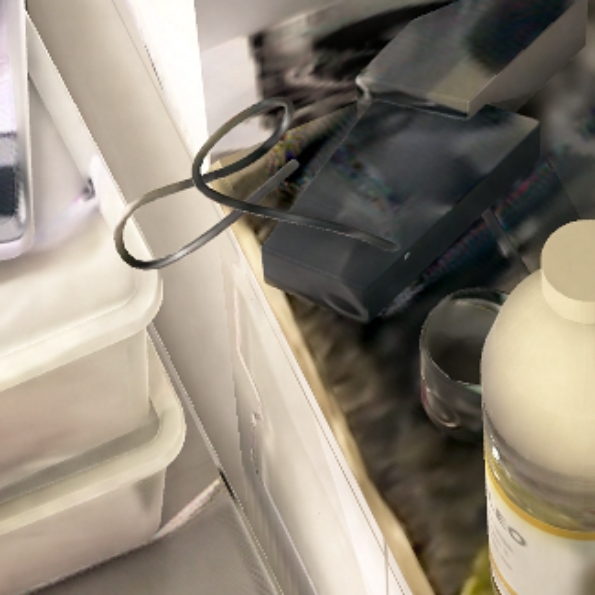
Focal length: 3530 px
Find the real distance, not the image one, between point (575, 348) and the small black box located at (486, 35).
It's about 0.32 meters.

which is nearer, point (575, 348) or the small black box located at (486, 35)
The nearer one is point (575, 348).

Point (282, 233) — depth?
It's about 1.55 meters away.

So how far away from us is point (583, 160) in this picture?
It's 1.60 meters away.

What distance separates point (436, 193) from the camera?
1.55 meters from the camera.

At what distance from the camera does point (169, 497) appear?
Depth: 1.80 meters.

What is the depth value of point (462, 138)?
Its depth is about 1.57 meters.

